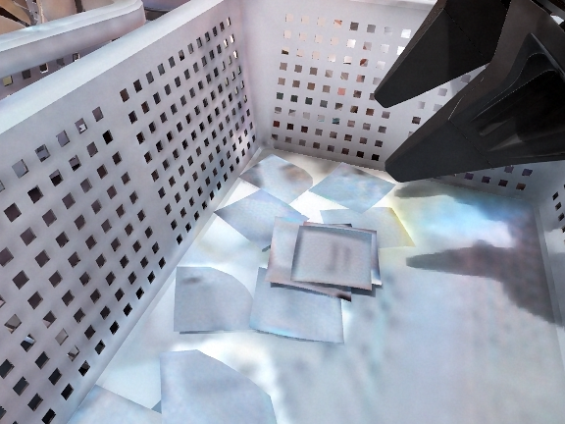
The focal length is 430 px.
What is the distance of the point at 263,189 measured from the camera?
32.6 centimetres

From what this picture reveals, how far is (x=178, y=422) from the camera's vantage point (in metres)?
0.19

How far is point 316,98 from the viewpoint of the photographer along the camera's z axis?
0.35 metres

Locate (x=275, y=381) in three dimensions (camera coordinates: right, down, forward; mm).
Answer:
(-4, 84, 214)

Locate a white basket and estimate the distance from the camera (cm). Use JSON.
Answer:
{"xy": [482, 253], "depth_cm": 29.1}

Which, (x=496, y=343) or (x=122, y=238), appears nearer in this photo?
(x=122, y=238)

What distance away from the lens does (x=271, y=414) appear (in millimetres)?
199

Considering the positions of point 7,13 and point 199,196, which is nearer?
point 199,196

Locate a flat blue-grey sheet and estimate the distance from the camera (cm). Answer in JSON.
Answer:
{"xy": [208, 299], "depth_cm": 24.4}

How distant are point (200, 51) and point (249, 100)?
0.08 meters

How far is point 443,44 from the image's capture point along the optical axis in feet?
0.71

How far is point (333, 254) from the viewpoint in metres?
0.27

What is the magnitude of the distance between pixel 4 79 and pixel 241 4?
0.623 ft

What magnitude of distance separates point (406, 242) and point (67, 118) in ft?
0.71

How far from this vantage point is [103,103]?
200mm

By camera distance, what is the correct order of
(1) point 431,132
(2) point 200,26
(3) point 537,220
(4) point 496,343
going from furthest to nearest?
1. (3) point 537,220
2. (2) point 200,26
3. (4) point 496,343
4. (1) point 431,132

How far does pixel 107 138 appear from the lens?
37.9cm

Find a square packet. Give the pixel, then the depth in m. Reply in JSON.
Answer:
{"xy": [333, 262], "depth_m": 0.260}

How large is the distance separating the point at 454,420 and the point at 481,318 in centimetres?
6.7

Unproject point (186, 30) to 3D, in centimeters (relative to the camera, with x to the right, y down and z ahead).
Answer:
(-5.9, -11.1, 26.2)
